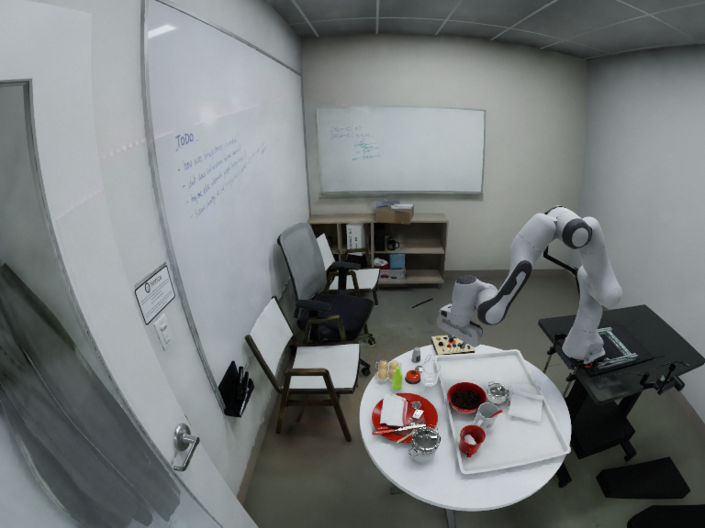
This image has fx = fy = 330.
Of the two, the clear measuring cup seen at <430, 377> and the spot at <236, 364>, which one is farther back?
The spot at <236, 364>.
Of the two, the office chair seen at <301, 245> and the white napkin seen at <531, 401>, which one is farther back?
The office chair.
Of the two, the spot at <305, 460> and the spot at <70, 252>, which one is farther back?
The spot at <305, 460>.
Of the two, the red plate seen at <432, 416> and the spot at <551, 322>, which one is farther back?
The spot at <551, 322>.
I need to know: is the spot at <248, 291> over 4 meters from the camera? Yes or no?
No.
